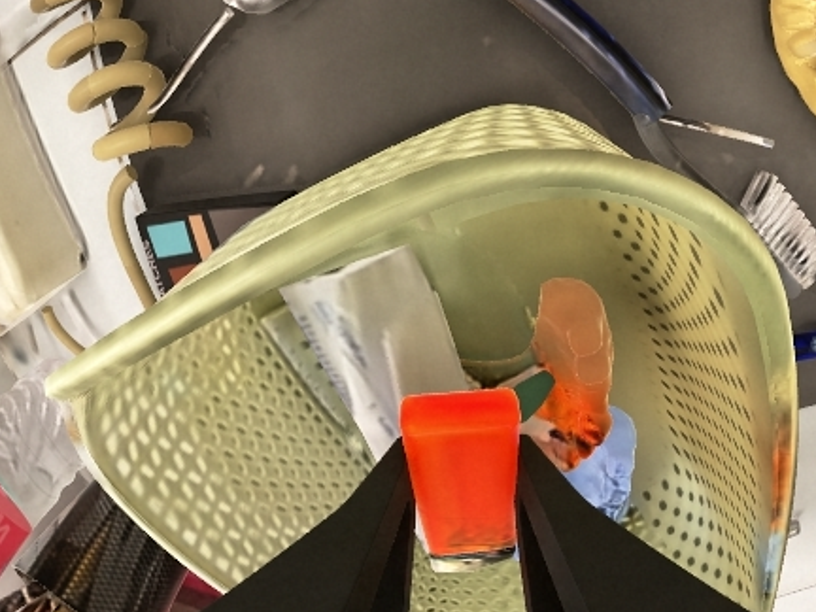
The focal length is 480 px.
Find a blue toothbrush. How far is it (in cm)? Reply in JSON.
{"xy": [601, 57], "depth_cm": 10.6}
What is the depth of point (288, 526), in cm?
11.3
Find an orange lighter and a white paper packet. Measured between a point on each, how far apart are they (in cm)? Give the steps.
Orange lighter: pixel (480, 465), depth ≈ 9.2 cm
White paper packet: pixel (373, 346), depth ≈ 12.4 cm
Difference across the image ≈ 3.4 cm
Depth difference = 12.4 - 9.2 = 3.2 cm
Distance = sqrt(difference across the image^2 + depth difference^2) = sqrt(3.4^2 + 3.2^2) = 4.7 cm
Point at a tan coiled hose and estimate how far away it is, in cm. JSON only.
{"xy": [89, 91], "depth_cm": 9.9}
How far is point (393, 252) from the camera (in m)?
0.132
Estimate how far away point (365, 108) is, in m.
0.127
